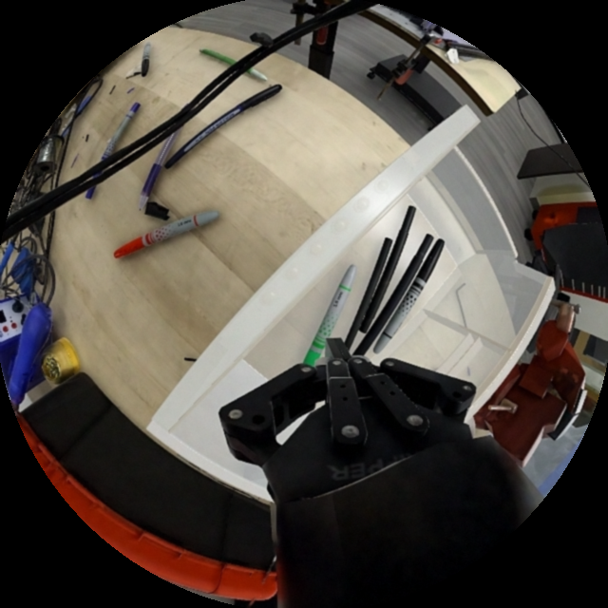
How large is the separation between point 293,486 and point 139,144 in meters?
0.16

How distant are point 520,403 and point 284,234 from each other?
42.3 centimetres

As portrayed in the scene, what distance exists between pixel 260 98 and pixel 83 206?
0.27 metres

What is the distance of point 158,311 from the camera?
192 millimetres

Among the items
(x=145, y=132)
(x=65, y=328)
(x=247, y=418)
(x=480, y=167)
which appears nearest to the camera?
(x=247, y=418)

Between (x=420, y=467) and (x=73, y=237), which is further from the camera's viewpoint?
(x=73, y=237)

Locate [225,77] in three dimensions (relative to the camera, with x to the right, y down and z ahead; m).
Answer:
(-0.046, -0.132, 0.067)

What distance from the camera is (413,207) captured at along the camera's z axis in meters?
0.17

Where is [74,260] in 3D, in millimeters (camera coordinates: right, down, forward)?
(-321, -61, 169)

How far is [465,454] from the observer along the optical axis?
1.08 inches

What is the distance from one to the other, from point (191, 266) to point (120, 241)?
0.351ft

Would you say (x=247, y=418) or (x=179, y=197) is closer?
(x=247, y=418)

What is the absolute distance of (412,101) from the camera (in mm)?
808

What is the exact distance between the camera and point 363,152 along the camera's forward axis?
16.8cm

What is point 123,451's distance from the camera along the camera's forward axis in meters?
0.17

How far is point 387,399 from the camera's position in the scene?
7.7 cm

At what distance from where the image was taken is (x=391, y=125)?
0.93 metres

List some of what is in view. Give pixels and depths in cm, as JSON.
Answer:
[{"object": "marker", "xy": [348, 275], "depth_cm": 18.1}]
